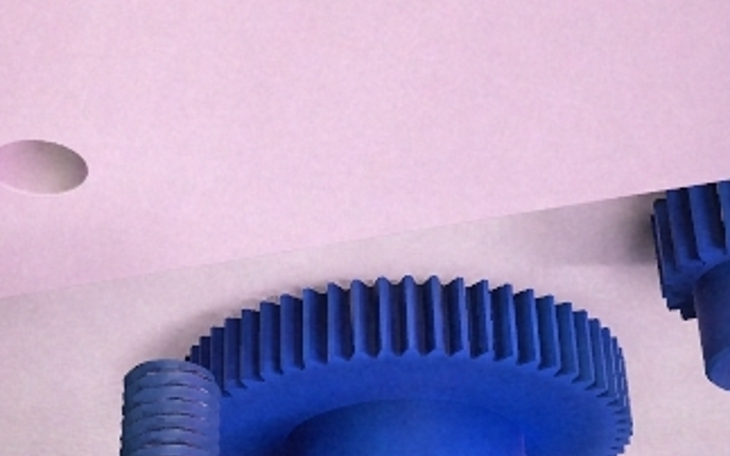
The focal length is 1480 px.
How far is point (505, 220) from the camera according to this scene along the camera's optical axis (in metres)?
0.173

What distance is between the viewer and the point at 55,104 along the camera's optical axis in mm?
127

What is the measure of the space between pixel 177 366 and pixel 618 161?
0.153ft

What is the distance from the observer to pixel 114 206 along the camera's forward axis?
142 mm

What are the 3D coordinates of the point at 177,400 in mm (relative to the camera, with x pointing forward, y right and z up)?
(115, -15, -14)

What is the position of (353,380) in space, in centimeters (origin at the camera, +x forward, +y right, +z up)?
(18.5, -0.1, -1.9)

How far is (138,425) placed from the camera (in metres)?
0.115

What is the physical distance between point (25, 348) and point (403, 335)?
54 millimetres

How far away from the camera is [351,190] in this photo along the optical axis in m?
0.141

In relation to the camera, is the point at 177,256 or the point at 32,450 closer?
the point at 177,256

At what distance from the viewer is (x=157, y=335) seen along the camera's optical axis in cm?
19.5

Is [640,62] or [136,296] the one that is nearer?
[640,62]

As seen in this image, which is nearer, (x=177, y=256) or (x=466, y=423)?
(x=177, y=256)

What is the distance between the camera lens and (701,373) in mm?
210

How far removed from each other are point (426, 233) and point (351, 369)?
0.067 feet

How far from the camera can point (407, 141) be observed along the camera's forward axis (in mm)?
134

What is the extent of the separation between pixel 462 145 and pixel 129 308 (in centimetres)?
6.8
